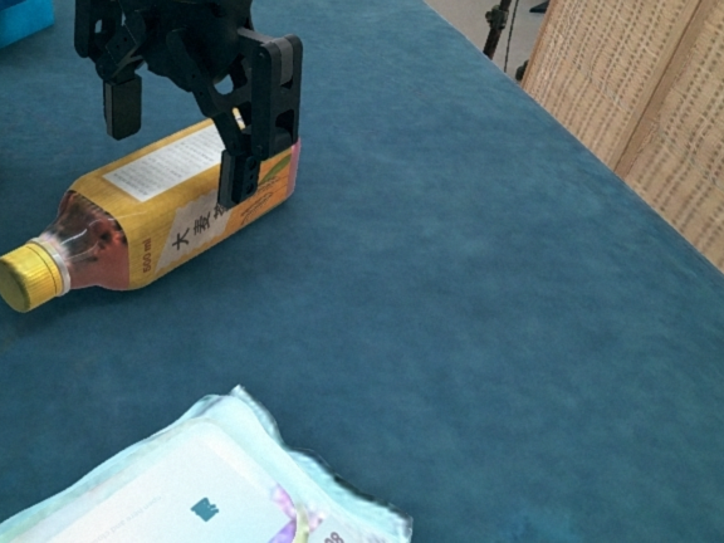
the lamp stand at 495,16 observed depth (m)	1.29
the surface at 246,464 depth (from camera) (m)	0.26
3D distance between the surface at 246,464 and the lamp stand at 495,16 (m)	1.19
the surface at 649,89 camera depth (m)	1.32
camera depth of the surface at 665,140 (m)	1.29
depth of the surface at 179,461 (m)	0.26
camera proximity the surface at 108,130 vs the surface at 591,137	surface at 108,130
the surface at 590,24 depth value (m)	1.52
